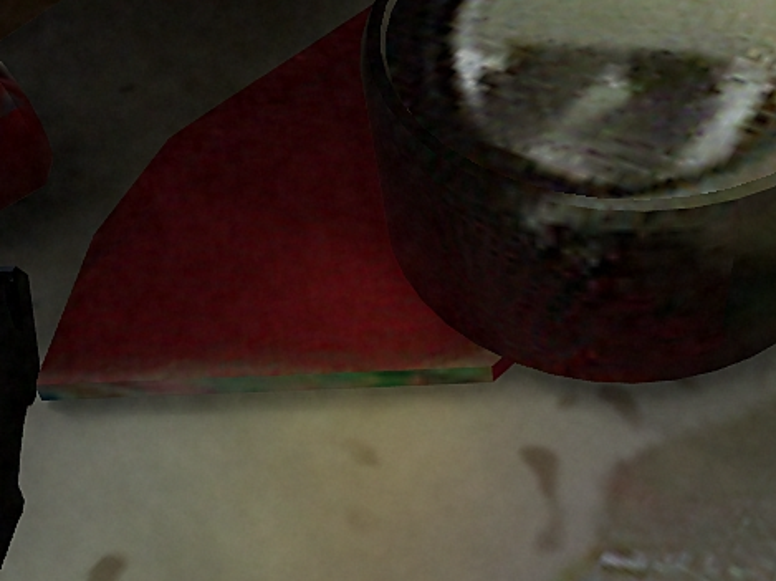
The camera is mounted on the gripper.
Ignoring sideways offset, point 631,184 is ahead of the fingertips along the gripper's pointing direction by 1 inch.
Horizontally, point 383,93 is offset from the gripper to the left.
